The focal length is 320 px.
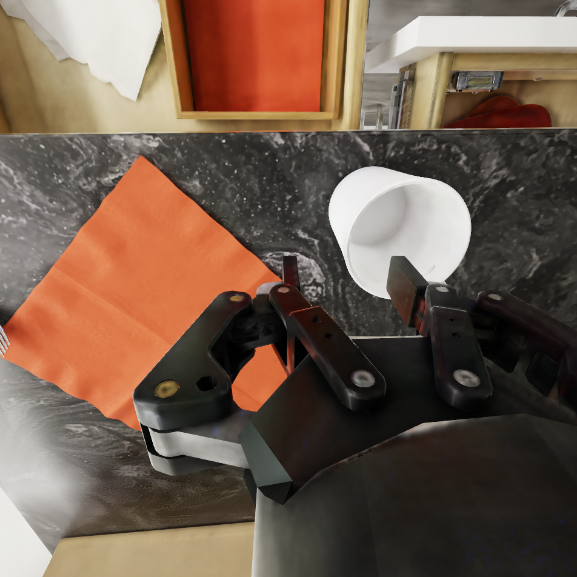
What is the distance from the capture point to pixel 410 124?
328mm

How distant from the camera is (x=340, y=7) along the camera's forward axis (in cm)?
26.1

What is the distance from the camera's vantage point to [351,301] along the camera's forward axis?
293mm

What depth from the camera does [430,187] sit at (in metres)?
0.181

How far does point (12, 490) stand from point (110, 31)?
0.537 meters

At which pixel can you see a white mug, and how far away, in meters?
(373, 205), 0.246 meters

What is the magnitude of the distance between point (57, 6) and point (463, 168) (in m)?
0.398

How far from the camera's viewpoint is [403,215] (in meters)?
0.248

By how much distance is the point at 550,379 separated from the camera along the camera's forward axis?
10.8cm

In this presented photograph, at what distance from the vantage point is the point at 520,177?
24.7cm

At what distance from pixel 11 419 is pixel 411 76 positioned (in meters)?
0.549

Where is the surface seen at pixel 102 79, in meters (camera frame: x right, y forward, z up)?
(-0.193, 0.328, 0.216)

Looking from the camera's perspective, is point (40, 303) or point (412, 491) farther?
point (40, 303)

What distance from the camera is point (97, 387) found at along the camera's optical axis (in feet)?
1.063

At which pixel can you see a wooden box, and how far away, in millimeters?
(171, 5), 270 millimeters

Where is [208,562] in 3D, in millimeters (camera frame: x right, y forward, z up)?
(-106, 421, -363)

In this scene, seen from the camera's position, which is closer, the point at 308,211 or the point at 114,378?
the point at 308,211

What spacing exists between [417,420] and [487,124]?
0.400 m

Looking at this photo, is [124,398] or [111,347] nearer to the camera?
[111,347]
